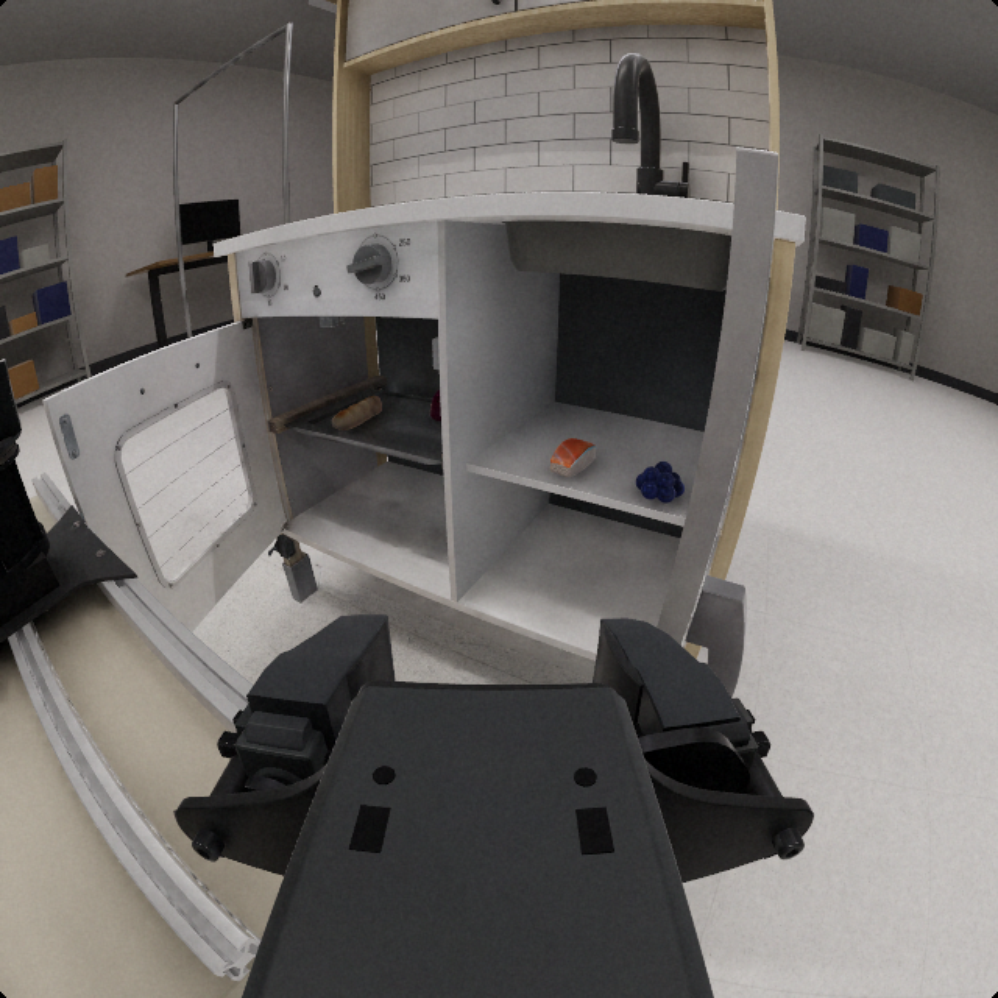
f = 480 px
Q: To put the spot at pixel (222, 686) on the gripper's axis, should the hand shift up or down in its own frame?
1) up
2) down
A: 2)
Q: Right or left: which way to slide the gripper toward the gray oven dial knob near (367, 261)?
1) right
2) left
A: 2)
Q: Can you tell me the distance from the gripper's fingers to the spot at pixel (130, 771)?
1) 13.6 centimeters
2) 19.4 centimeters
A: 2)
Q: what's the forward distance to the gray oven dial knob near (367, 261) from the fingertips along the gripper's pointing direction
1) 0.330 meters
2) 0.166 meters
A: 1)
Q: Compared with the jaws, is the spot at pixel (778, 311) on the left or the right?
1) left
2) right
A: 2)
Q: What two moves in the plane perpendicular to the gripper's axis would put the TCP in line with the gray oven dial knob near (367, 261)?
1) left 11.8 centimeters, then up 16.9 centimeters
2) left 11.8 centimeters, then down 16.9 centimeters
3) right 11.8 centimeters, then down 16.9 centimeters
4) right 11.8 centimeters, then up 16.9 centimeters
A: 1)
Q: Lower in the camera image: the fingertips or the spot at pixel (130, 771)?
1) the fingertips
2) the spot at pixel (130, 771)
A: 2)
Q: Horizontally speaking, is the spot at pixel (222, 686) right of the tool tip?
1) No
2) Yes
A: 1)
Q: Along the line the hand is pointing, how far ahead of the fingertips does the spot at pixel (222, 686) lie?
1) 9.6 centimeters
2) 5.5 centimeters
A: 2)
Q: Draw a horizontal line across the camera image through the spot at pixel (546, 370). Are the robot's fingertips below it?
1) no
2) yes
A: 2)
